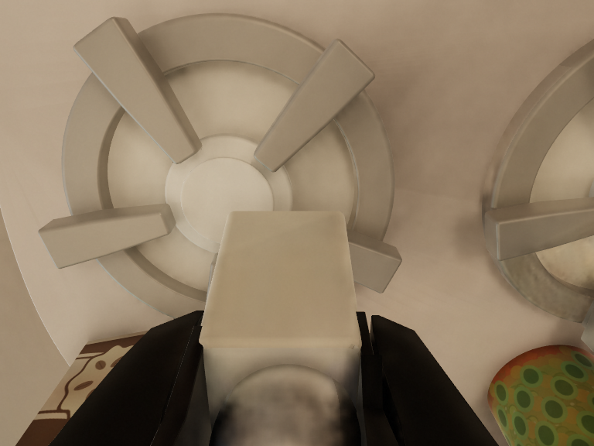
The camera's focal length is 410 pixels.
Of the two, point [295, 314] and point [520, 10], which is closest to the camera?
point [295, 314]
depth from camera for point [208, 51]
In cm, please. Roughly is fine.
14
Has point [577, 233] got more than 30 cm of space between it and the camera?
No.
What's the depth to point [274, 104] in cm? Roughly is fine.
16
